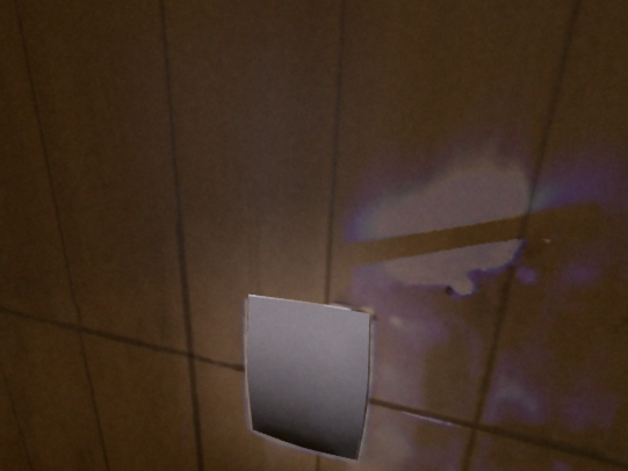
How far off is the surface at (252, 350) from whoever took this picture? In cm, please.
31.9 centimeters
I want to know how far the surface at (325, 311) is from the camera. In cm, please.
29.0 centimeters
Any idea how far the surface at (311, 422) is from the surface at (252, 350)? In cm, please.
6.1 centimeters
